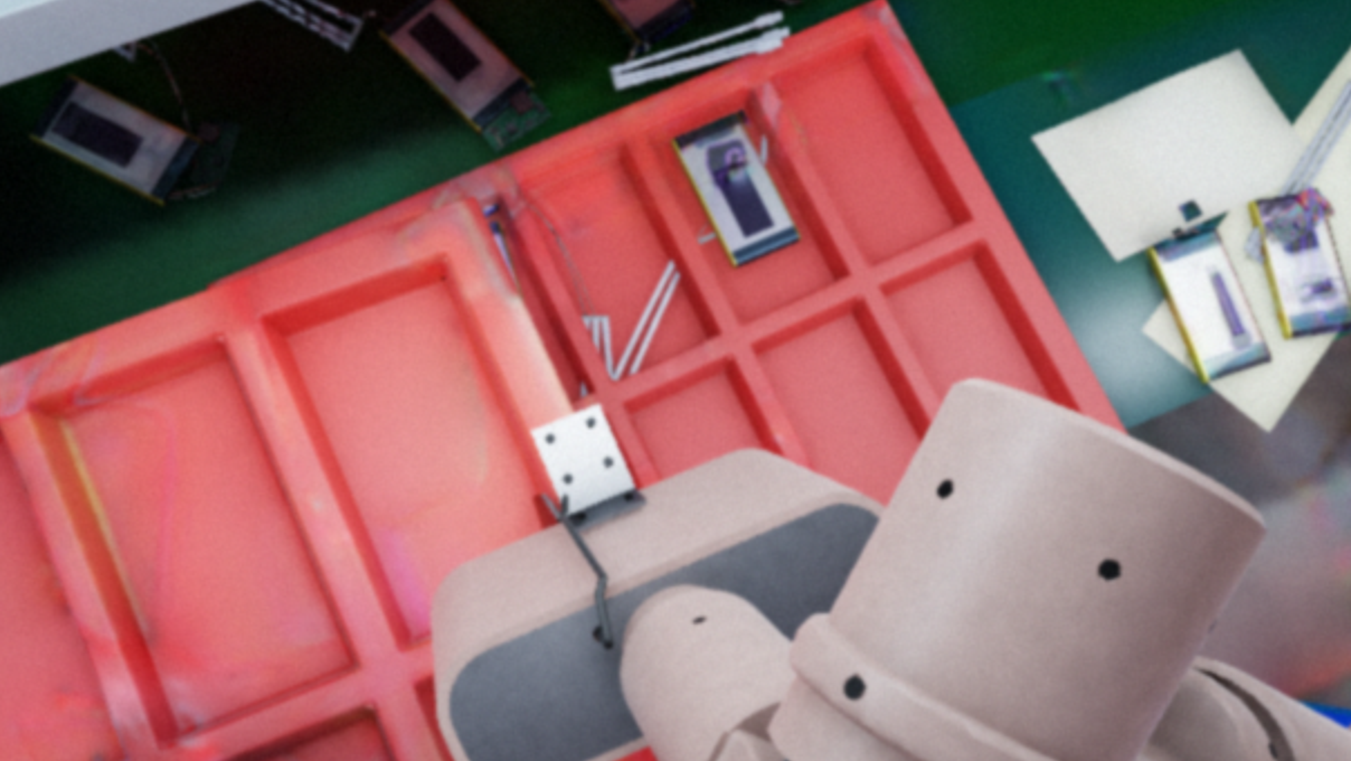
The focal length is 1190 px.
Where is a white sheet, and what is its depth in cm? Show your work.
Position in the image: (1112, 171)
Endpoints: (1144, 89), (1204, 221)
Size in the image = √((1204 − 1144)² + (221 − 89)²) = 145 px
Actual size ≈ 11.6 cm
Depth = focal length × actual size ÷ size in the image = 1190 × 11.6 ÷ 145 = 95.2 cm
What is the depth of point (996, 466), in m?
0.197
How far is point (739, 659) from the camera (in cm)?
28.2
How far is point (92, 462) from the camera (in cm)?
54.6
